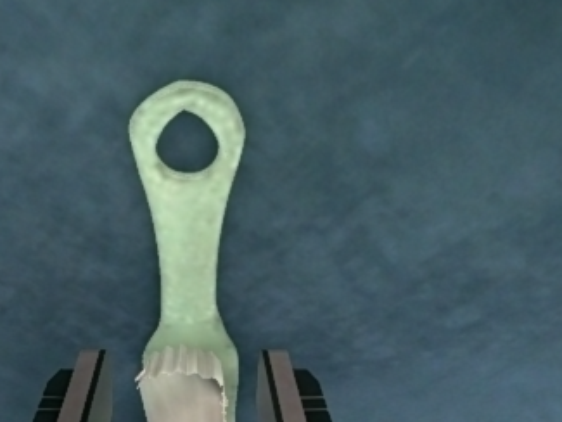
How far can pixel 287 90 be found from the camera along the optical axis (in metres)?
0.15

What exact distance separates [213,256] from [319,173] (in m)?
0.04

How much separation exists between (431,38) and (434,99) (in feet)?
0.05

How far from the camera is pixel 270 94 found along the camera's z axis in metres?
0.15

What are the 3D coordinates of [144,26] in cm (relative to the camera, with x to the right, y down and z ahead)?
(-3.4, -4.4, 13.4)

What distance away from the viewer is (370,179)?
0.545 ft

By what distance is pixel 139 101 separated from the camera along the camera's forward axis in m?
0.14

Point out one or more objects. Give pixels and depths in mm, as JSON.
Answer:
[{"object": "light green brush", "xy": [187, 358], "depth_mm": 187}]

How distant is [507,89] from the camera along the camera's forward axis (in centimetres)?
15.7

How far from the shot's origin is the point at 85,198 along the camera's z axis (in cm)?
15.7

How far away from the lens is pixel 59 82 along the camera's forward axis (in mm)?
138

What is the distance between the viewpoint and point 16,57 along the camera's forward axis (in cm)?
13.3

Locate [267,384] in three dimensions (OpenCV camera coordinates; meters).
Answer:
(-0.004, 0.042, 0.131)

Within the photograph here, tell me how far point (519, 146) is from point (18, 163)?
0.458ft
